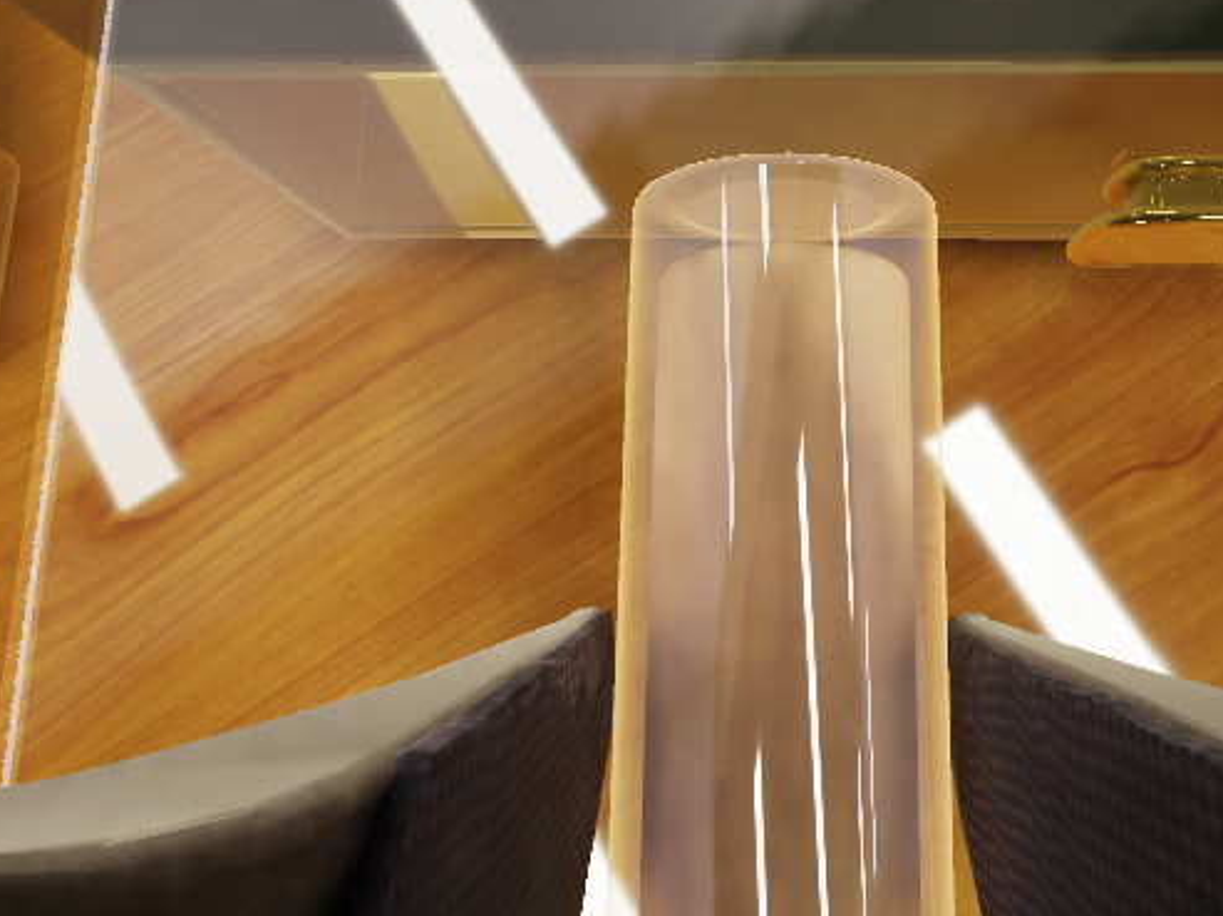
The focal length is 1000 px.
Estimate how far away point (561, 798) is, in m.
0.074
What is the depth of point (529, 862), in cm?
6.4
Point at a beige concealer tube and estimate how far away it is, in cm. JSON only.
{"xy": [772, 659], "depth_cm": 8.0}
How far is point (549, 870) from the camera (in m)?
0.071
